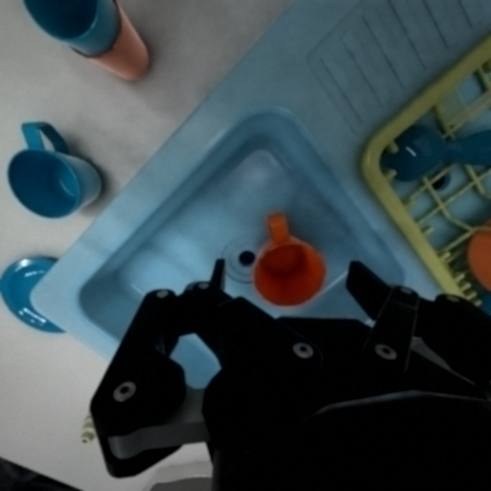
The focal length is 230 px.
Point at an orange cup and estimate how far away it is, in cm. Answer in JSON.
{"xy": [299, 264], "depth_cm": 21.4}
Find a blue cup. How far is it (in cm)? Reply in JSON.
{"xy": [57, 176], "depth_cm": 22.0}
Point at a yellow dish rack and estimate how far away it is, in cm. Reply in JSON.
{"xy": [479, 55], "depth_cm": 12.0}
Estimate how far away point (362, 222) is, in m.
0.17
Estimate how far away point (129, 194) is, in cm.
14.8
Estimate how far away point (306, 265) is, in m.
0.20
